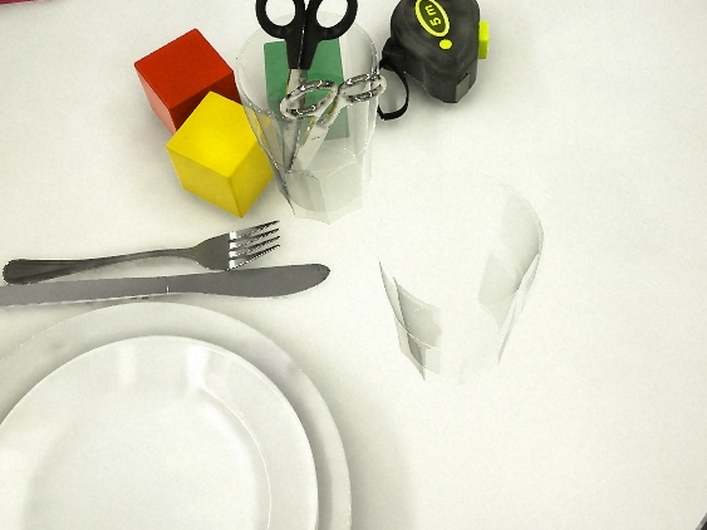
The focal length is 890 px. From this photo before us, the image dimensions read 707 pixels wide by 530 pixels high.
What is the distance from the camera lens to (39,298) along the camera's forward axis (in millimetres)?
549

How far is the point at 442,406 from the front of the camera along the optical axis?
0.505m

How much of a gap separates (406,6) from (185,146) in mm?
181

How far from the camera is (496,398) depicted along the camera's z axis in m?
0.505

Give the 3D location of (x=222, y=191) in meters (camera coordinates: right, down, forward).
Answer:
(-0.081, -0.046, 0.550)

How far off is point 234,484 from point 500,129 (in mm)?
286

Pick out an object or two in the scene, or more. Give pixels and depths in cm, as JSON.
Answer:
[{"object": "black handled utensil", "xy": [312, 25], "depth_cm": 47.7}, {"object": "yellow cube", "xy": [227, 157], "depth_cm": 53.4}, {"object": "silver knife", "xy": [264, 284], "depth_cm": 54.6}, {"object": "empty clear glass", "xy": [453, 294], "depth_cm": 52.7}, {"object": "black tape measure", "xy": [433, 58], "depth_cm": 58.2}]

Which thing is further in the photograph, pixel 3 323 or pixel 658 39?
pixel 658 39

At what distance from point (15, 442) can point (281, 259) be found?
189mm

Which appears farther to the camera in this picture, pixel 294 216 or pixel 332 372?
pixel 294 216

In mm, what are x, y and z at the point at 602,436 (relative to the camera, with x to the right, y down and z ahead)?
(134, 93, 492)

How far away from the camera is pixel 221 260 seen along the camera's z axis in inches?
21.86

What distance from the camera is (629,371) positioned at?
509 millimetres

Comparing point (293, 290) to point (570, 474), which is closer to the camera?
point (570, 474)

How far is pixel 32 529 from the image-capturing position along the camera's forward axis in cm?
47.0

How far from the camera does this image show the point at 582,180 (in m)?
0.570

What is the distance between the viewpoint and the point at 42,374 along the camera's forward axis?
50.8cm

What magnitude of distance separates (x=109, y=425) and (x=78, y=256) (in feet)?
0.414
